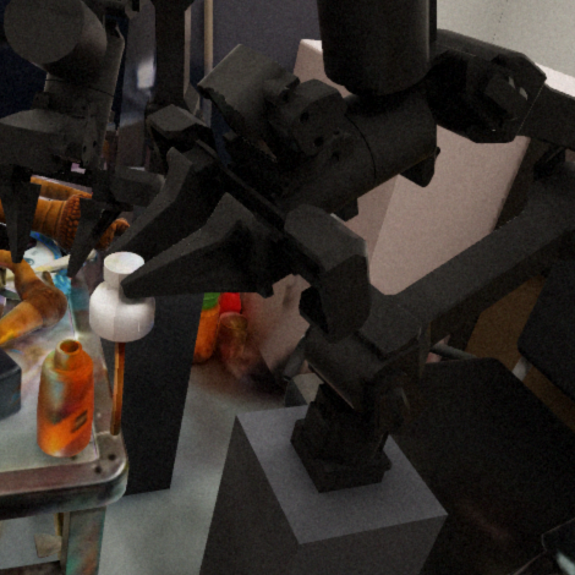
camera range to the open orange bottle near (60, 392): 50.3 centimeters
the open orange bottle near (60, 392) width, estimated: 4.4 centimeters
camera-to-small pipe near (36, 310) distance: 65.7 centimeters
